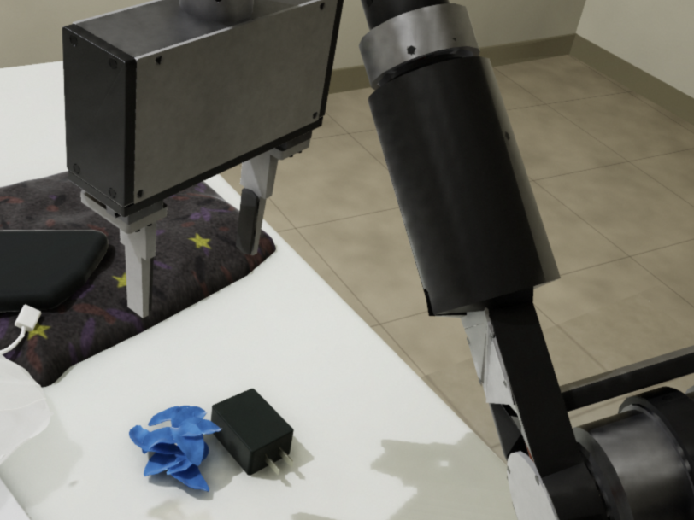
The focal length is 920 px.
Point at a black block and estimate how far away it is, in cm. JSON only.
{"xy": [242, 417], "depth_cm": 66.2}
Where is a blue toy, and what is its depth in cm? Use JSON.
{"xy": [185, 430], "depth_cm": 63.7}
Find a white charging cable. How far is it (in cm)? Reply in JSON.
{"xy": [25, 317], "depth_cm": 70.4}
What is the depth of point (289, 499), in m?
0.643
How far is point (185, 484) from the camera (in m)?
0.640
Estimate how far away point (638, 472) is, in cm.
34.9
